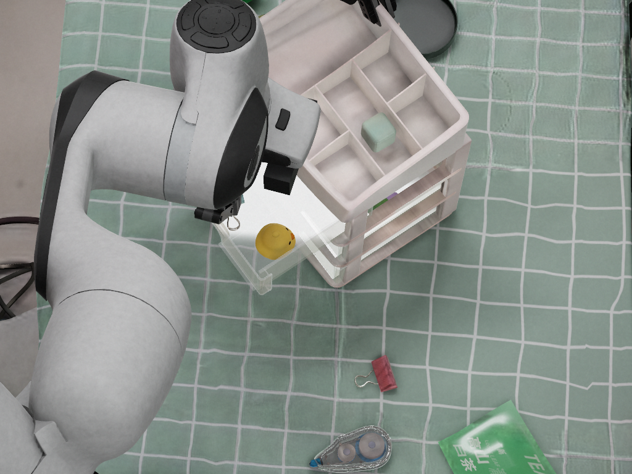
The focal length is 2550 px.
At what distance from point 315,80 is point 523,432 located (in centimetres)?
42.0

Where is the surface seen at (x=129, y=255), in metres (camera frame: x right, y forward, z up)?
(-0.149, 2.041, -0.015)

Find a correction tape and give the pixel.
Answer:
[374, 447]

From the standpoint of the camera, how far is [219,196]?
220.3 centimetres

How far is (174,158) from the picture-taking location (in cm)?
218.7

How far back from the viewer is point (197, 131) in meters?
2.186

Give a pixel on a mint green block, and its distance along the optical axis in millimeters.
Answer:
(379,123), 2495 millimeters

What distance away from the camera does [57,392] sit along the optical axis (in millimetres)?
1942

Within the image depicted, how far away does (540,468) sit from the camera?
2.595 metres

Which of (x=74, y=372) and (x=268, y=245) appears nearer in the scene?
(x=74, y=372)

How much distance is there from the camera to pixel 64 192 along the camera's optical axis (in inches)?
83.64

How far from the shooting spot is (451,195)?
2638mm

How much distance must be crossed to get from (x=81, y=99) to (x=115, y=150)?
0.176 feet

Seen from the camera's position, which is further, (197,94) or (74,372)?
(197,94)

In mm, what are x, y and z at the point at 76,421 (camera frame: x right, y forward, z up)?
(-182, 1942, -140)

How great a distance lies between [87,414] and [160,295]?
128 mm

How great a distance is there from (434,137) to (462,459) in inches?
13.18

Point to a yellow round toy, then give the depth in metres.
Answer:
[273, 245], 2.510 metres

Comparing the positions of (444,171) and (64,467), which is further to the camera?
(444,171)

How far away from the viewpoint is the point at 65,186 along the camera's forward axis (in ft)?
6.990
